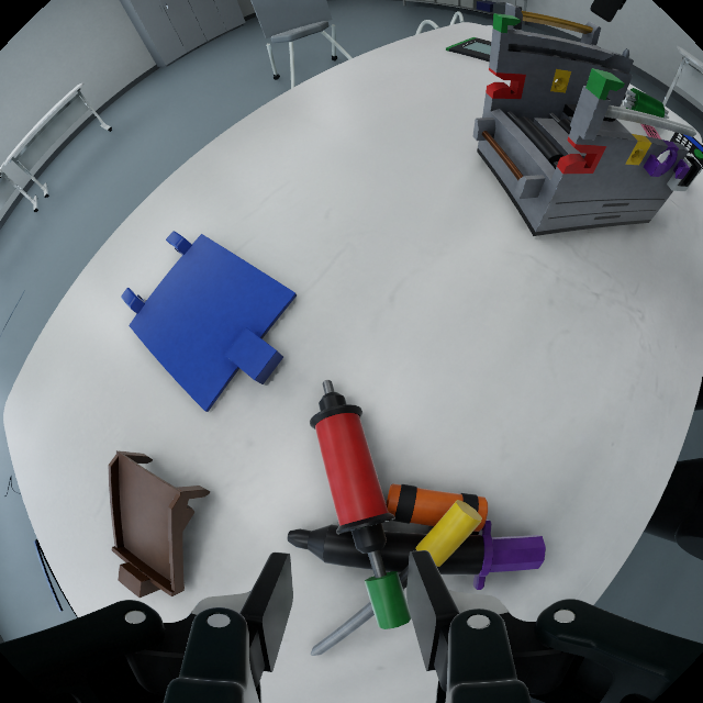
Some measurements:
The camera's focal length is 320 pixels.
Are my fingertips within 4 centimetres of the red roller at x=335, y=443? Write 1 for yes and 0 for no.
0

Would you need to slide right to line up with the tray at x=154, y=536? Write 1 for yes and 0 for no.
0

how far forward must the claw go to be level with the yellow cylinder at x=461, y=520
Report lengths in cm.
3.6 centimetres

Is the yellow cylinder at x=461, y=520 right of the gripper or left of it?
Right

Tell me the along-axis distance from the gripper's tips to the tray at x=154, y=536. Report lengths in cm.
8.1 centimetres

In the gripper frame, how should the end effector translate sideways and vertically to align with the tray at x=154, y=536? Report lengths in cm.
Left: 13.5 centimetres and down: 4.3 centimetres

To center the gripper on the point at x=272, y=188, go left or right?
Left

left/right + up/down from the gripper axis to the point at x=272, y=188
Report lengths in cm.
Left: 7.5 centimetres and up: 25.2 centimetres

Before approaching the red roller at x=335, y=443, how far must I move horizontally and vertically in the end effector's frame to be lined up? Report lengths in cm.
Left: 0.8 centimetres and up: 3.6 centimetres

